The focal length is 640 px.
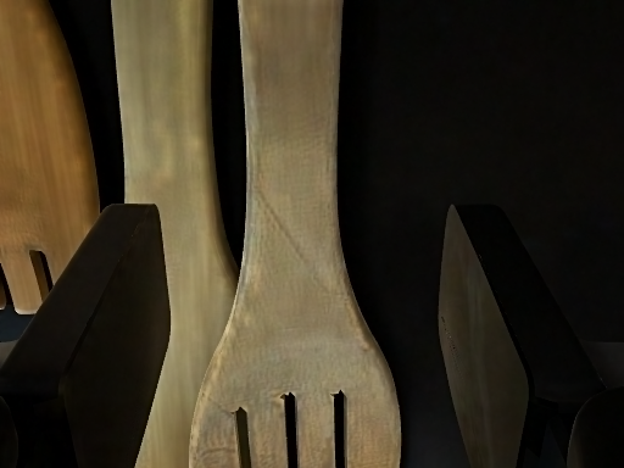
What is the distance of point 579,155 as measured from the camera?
138mm

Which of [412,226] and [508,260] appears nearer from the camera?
[508,260]

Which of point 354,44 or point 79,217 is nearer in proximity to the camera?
point 354,44

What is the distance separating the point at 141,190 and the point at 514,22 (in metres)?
0.089

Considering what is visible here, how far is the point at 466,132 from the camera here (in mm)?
139

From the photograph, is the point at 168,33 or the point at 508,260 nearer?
the point at 508,260

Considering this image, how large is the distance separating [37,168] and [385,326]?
3.69 inches

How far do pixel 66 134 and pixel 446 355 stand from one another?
0.101 m

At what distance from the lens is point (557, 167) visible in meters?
0.140

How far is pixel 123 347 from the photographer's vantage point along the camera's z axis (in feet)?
0.226

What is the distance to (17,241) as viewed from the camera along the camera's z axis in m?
0.162

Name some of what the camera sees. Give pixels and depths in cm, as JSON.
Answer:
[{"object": "light wooden slotted spatula", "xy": [285, 323], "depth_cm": 15.1}]

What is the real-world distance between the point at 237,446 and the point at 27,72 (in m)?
0.105

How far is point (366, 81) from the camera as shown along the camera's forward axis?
0.137m

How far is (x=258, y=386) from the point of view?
0.528 ft

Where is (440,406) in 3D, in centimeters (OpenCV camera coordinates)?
(3.5, 4.7, 17.6)

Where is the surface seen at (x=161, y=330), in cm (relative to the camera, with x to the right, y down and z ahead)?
(-2.0, 1.3, 8.7)

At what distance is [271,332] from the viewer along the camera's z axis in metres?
0.151
